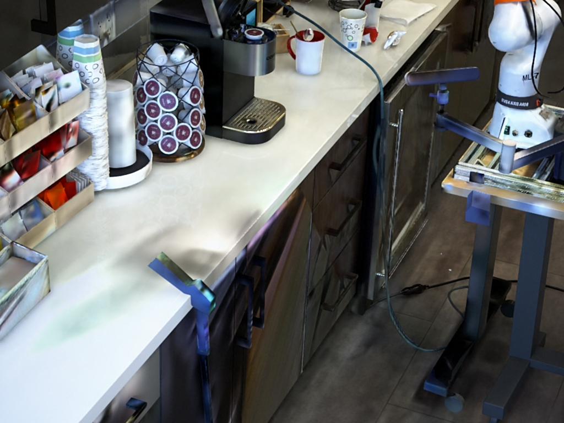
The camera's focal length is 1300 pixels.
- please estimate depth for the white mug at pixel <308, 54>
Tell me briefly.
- Roughly 12.7 ft from the viewpoint.
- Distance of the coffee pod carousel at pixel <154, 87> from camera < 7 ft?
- No.
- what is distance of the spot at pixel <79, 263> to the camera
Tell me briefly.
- Somewhere near 9.8 ft.
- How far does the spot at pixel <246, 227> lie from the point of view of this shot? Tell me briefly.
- I'd say 10.4 ft.
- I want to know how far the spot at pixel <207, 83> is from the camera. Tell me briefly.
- The camera is 11.4 ft from the spot at pixel <207, 83>.
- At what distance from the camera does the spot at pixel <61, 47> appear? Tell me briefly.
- It's about 10.3 ft away.
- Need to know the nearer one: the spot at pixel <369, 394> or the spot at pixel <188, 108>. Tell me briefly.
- Going with the spot at pixel <188, 108>.
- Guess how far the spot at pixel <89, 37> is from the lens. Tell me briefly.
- 10.2 ft, roughly.
